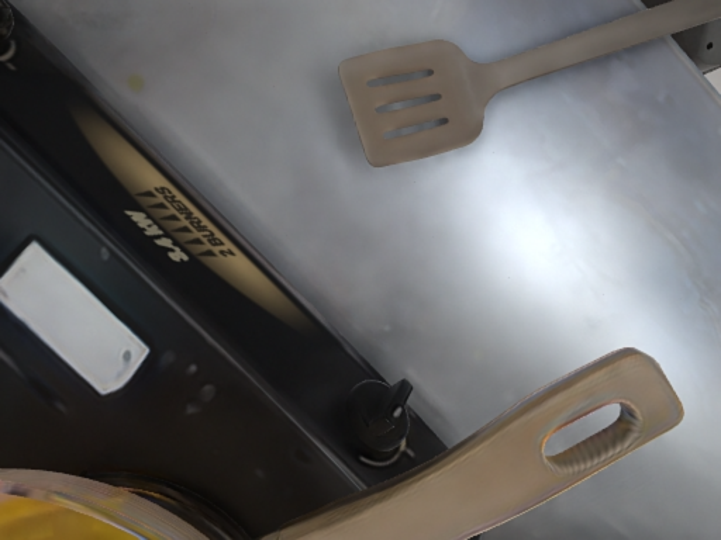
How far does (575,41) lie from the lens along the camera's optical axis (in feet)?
1.40

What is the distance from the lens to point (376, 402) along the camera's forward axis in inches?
15.14

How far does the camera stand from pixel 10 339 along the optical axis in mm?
359

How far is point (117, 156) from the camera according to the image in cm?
39.1

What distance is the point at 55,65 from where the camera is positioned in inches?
16.02

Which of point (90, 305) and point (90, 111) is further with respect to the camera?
point (90, 111)

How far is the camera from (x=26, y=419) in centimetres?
36.4

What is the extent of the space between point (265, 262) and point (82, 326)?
0.12m

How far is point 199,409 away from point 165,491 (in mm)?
51

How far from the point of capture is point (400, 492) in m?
0.23

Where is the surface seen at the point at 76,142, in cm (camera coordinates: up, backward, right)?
(7.8, -37.5, -17.3)

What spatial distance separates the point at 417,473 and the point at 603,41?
1.108 feet

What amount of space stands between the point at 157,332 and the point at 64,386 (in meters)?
0.07

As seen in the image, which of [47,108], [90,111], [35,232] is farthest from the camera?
[90,111]

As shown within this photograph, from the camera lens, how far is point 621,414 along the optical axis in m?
0.22

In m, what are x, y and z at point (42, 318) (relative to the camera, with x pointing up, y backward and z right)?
(-0.028, -0.357, -0.184)

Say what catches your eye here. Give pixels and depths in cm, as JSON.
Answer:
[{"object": "beige slotted spatula", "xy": [482, 80], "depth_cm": 43.2}, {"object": "beige wok", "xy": [456, 505], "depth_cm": 22.5}]

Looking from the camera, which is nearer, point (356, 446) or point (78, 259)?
point (78, 259)
